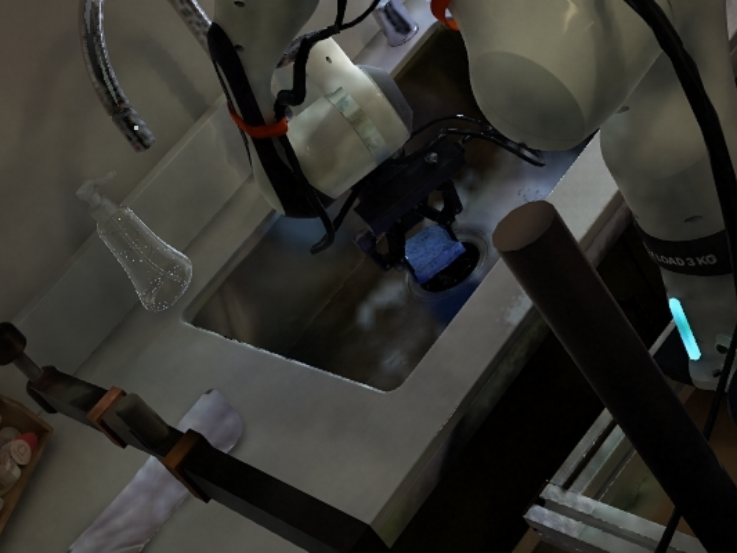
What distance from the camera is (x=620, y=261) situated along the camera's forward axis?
136.0 centimetres

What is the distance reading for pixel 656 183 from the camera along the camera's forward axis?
3.193 feet

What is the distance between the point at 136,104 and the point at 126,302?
254mm

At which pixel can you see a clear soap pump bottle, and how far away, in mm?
[141, 253], 1573 mm

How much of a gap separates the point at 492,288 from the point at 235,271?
0.437 metres

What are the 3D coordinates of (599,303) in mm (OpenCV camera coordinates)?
(111, 13, 620)

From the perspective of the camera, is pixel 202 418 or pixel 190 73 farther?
pixel 190 73

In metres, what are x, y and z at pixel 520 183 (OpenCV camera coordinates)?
(0.201, -0.123, 1.700)

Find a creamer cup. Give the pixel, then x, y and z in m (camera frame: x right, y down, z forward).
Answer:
[0,465], at (-0.424, 0.217, 1.473)

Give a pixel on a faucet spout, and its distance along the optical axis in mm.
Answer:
(94, 53), 1387 mm

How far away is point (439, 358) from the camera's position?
1.269 m

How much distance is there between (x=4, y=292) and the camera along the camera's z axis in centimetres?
156.7

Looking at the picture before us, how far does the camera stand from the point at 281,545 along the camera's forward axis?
1200 millimetres

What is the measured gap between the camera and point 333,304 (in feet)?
5.639

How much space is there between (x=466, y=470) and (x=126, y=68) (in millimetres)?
707

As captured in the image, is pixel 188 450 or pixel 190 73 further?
pixel 190 73

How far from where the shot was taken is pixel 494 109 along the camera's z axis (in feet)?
2.909

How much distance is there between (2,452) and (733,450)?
2.752 ft

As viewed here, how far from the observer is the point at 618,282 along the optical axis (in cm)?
136.4

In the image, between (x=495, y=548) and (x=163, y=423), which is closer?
(x=163, y=423)
